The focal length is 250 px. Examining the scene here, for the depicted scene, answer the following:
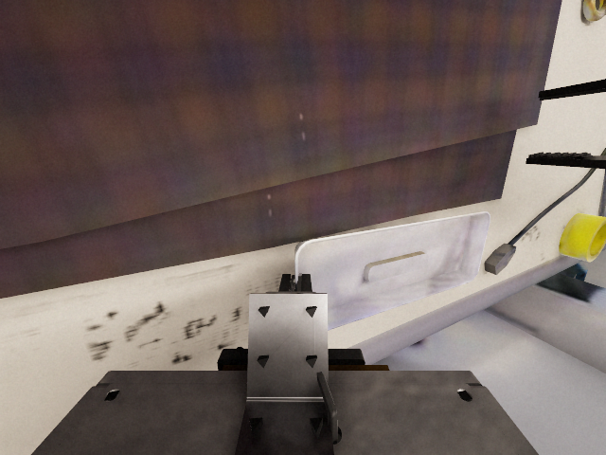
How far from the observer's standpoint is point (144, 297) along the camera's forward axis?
208 mm

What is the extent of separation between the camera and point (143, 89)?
167 millimetres

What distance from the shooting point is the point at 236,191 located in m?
0.211

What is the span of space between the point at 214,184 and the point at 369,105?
168mm

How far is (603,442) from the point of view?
3.506ft

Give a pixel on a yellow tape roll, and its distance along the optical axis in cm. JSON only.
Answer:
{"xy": [583, 246], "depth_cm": 52.3}

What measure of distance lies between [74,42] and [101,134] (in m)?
0.051

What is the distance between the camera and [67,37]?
14.5 cm

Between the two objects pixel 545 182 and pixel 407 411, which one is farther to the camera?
pixel 545 182

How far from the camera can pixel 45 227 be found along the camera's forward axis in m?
0.164

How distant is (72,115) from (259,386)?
193 mm

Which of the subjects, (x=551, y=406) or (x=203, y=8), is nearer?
(x=203, y=8)

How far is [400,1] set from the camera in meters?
0.230

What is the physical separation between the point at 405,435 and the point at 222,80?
0.733 ft

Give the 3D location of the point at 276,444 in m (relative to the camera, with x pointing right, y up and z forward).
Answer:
(-0.007, -0.061, 0.070)

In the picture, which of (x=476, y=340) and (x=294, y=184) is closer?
(x=294, y=184)

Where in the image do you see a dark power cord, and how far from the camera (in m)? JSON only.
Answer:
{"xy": [504, 256], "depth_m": 0.424}

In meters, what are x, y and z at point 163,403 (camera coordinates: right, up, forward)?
(-0.047, -0.059, 0.083)

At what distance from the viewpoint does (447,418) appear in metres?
0.078
